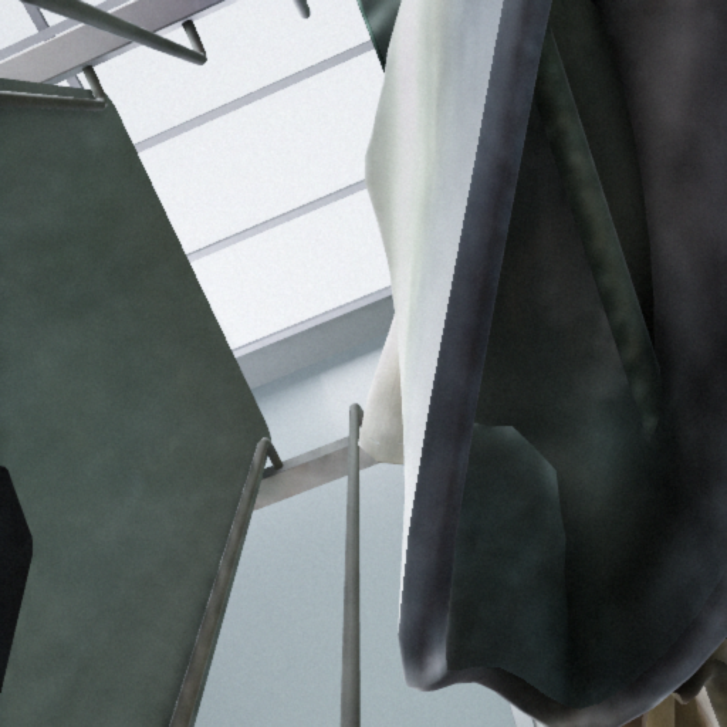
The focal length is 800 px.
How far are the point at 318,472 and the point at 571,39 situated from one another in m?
0.64

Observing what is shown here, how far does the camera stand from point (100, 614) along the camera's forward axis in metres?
0.39

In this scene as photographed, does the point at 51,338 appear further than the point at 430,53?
Yes

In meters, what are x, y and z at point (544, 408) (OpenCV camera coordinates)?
(0.058, 0.014, 0.257)

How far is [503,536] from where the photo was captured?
7.07 inches

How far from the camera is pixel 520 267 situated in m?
0.24

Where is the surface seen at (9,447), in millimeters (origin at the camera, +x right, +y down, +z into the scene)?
(-163, 39, 367)

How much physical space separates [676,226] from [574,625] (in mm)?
93

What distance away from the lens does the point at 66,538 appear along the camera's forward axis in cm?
38.4

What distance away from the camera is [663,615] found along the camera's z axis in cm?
16.5

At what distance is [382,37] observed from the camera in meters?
0.72

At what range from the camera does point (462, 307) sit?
119mm

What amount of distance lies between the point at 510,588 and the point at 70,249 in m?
0.43

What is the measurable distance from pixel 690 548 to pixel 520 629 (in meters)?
0.04

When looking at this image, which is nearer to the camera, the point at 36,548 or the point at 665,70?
the point at 665,70

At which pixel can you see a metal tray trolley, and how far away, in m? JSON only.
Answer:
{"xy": [301, 472], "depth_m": 0.781}

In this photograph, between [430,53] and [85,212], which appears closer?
[430,53]

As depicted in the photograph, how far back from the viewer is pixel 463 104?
0.14 metres
